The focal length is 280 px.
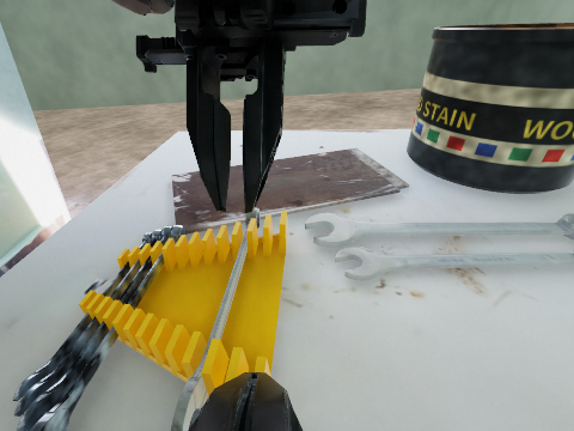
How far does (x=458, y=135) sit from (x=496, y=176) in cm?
4.7

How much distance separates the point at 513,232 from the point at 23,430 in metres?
0.275

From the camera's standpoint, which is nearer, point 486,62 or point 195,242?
point 195,242

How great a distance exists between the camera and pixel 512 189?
0.247 m

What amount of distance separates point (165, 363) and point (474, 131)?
0.904 ft

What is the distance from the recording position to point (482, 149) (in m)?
0.240

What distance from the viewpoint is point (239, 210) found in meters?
0.221

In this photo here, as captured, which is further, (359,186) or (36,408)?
(359,186)

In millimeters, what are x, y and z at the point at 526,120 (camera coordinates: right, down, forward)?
(179, -71, 217)

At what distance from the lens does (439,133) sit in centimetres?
26.2

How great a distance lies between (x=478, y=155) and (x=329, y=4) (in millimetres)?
200

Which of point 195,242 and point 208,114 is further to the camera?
point 195,242

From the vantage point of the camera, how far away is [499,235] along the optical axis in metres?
0.200

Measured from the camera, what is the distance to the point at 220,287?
0.526 ft

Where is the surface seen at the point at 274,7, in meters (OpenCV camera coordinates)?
(-0.006, -0.082, 0.109)

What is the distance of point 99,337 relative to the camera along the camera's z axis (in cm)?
12.5

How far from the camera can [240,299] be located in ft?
0.504
